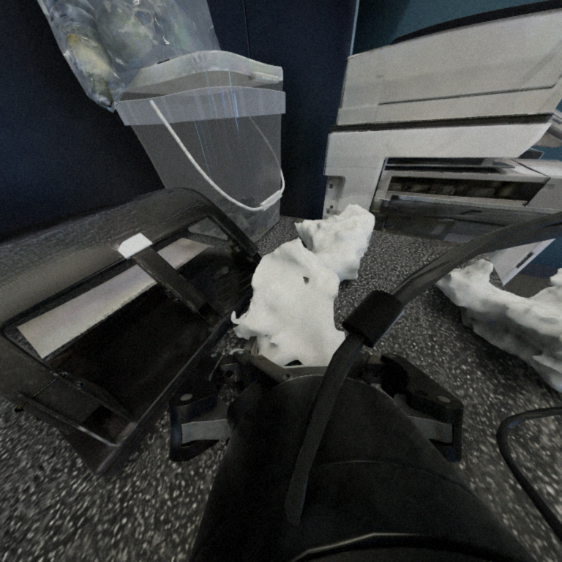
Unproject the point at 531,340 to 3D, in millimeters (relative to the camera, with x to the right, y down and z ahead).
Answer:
(211, 50, 149)

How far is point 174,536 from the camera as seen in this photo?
11.2cm

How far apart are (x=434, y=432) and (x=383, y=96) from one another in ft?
2.367

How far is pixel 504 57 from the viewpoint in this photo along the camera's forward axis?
365mm

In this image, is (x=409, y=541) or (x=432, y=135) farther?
(x=432, y=135)

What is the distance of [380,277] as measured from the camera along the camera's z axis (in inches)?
10.86

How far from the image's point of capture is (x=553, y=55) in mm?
342

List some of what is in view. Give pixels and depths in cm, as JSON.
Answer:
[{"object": "white crumpled paper", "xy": [342, 237], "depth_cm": 24.8}, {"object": "beige paper strip", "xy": [39, 334], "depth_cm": 23.1}]

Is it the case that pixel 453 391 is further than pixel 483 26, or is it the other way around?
pixel 483 26

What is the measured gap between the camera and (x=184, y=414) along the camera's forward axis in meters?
0.080

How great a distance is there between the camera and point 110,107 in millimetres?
239

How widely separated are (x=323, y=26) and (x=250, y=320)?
1344mm

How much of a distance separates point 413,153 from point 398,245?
0.388 m

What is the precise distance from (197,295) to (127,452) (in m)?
0.133

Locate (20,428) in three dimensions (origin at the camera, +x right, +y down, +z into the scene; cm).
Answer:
(-23.6, 13.3, 15.9)

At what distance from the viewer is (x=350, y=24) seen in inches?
40.05

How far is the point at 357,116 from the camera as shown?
524 mm

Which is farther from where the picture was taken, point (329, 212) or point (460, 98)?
point (329, 212)
